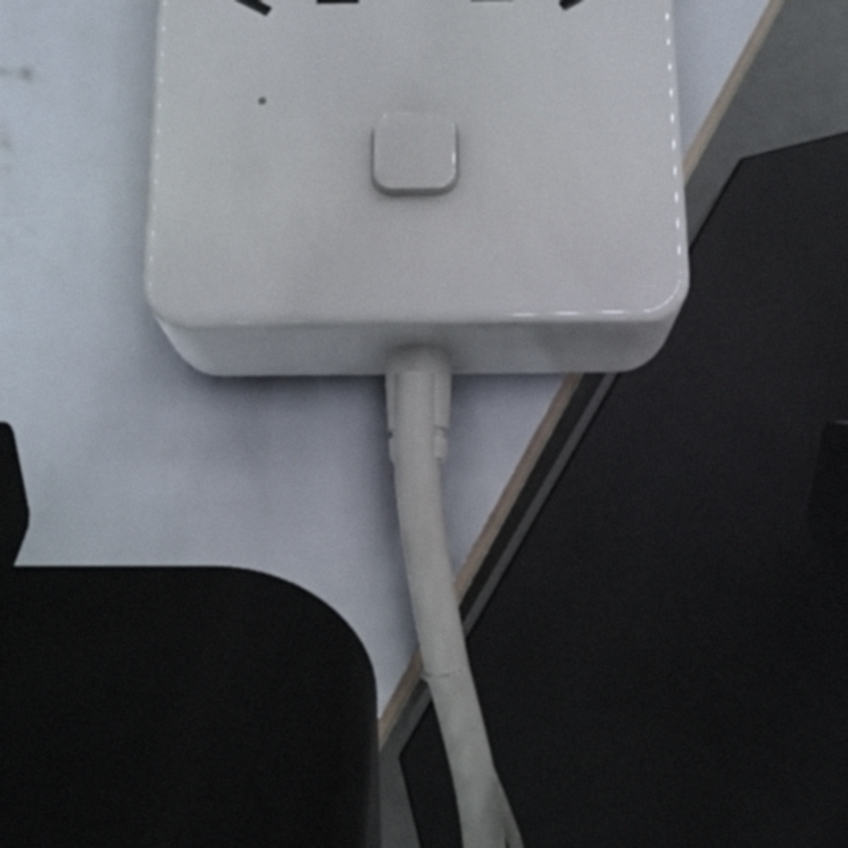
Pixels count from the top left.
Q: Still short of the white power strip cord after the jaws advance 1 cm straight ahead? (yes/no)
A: yes
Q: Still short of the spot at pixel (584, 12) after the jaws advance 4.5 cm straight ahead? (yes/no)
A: yes
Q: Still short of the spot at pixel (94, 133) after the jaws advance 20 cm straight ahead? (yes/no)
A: no
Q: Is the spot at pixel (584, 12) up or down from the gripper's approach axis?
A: up
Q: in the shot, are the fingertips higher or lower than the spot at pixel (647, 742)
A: higher
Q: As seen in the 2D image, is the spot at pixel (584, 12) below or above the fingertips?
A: above
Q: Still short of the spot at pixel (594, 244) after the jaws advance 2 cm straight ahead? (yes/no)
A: yes
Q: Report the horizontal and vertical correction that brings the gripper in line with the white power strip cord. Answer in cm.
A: right: 0.2, then down: 2.4
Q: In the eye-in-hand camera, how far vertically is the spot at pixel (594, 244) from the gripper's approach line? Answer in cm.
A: up: 2.0
